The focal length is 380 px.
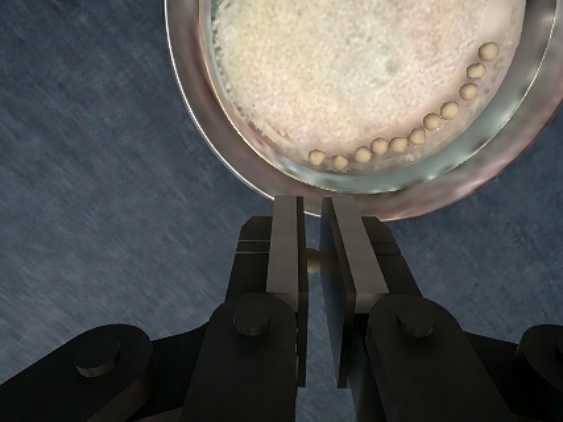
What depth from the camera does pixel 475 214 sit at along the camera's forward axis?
0.19 meters

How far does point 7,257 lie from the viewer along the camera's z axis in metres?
0.20

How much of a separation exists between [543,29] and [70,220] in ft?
0.71

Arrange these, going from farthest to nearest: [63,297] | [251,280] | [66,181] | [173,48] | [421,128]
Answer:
[63,297] → [66,181] → [421,128] → [173,48] → [251,280]

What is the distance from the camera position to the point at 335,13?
13.5 centimetres

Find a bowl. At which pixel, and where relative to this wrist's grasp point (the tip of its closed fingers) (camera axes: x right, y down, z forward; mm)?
(207, 82), offset (-33, -53, 43)

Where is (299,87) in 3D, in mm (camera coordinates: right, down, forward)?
(7, -46, 144)

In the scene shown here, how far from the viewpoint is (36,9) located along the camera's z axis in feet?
0.52

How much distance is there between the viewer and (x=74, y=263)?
204 mm

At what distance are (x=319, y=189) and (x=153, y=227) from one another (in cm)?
9.5

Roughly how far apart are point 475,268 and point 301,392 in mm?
128

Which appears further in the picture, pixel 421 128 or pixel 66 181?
pixel 66 181

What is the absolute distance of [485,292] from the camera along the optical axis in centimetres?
21.0

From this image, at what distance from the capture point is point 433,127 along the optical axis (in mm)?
144

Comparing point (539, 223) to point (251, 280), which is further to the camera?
point (539, 223)

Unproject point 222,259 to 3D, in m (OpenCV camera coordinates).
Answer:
(-0.031, 0.025, 0.202)

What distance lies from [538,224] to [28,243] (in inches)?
10.34

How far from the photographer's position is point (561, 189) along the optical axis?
187 millimetres
